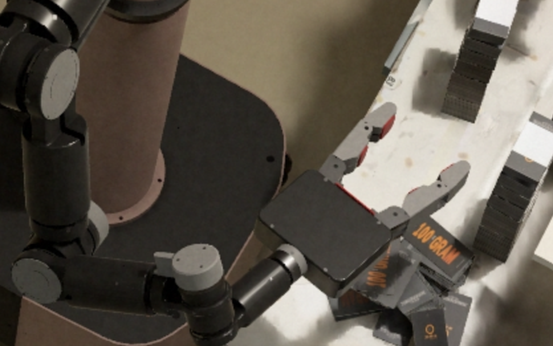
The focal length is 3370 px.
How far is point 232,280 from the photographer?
516.7 cm

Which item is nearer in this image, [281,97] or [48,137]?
[48,137]

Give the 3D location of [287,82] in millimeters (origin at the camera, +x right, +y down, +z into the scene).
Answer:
(17, -148, 5525)

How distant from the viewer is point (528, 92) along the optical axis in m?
4.71

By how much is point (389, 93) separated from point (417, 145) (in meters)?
0.09

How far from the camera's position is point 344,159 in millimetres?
4311

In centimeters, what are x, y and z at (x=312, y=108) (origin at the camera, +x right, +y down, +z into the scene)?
(5.9, -10.6, 551.0)

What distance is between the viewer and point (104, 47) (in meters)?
4.65

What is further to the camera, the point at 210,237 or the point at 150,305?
the point at 210,237

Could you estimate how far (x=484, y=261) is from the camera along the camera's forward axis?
15.035 ft

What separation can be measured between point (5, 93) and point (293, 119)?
4.796 ft

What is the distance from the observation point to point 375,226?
13.963 ft

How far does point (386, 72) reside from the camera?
4.73m

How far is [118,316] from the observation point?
502.5cm

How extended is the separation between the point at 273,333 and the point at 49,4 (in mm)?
620

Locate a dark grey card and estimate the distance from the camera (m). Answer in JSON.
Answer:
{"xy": [452, 256], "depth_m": 4.538}

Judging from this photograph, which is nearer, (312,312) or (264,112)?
(312,312)

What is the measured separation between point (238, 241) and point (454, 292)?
635 mm
